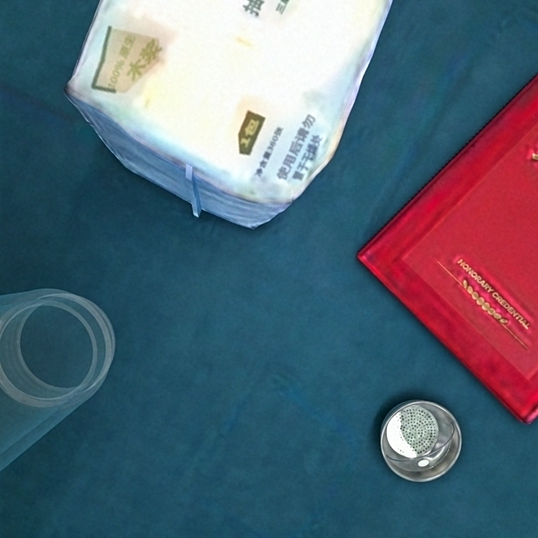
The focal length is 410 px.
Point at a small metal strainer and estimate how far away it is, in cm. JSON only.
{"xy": [419, 436], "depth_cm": 27.3}
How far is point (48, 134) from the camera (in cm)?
26.2
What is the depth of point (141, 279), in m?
0.27
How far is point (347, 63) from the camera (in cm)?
17.4
